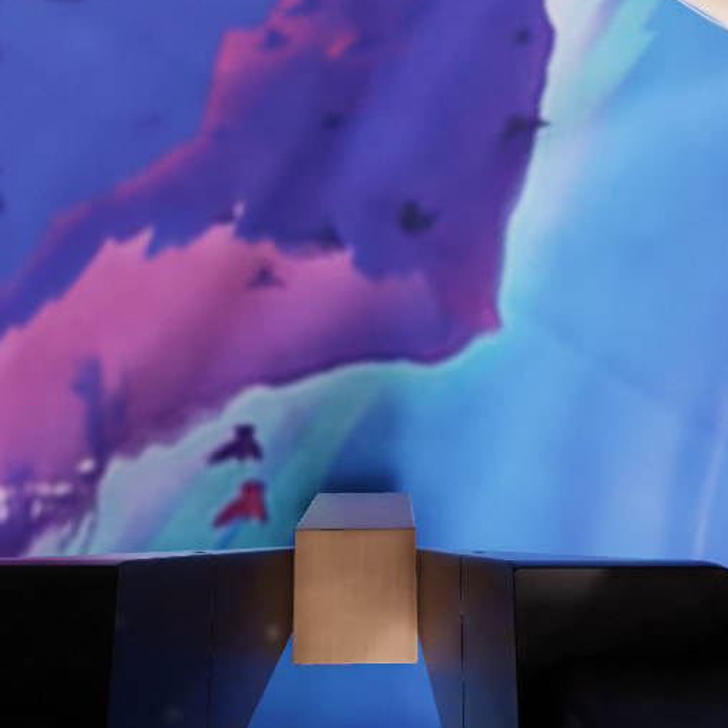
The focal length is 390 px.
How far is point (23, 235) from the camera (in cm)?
14.3
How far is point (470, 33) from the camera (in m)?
0.151
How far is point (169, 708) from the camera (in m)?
0.051
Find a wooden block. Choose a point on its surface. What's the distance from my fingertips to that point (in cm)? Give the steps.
Where the fingertips would meet: at (365, 562), depth ≈ 10.9 cm
Wooden block: at (340, 624), depth ≈ 9.2 cm
Forward = object depth − fingertip depth = 9.2 − 10.9 = -1.7 cm
Right of the fingertips ≈ -0.5 cm
Down from the fingertips ≈ 0.5 cm
Total distance = √(forward² + right² + down²) = √((-1.7)² + (-0.5)² + 0.5²) = 1.8 cm
